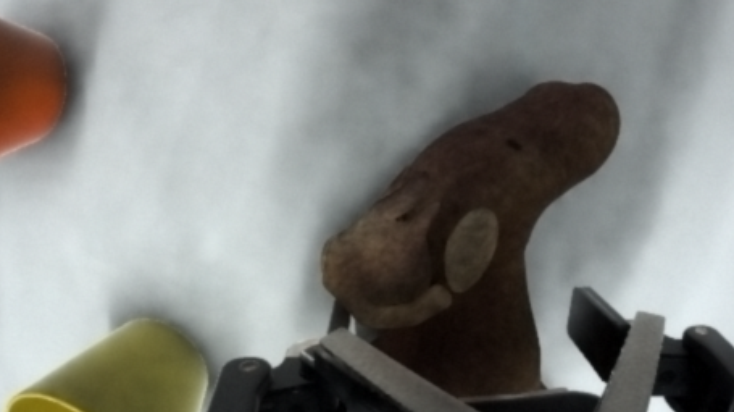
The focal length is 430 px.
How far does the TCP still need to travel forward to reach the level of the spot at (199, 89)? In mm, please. 15
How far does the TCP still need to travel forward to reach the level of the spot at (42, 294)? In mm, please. 13
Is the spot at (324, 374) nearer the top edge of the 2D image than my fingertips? no
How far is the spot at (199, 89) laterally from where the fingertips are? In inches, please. left by 4.3
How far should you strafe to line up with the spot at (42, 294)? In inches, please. left by 8.7
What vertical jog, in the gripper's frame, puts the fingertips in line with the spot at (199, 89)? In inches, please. up by 3.4
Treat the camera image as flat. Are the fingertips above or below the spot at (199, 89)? below
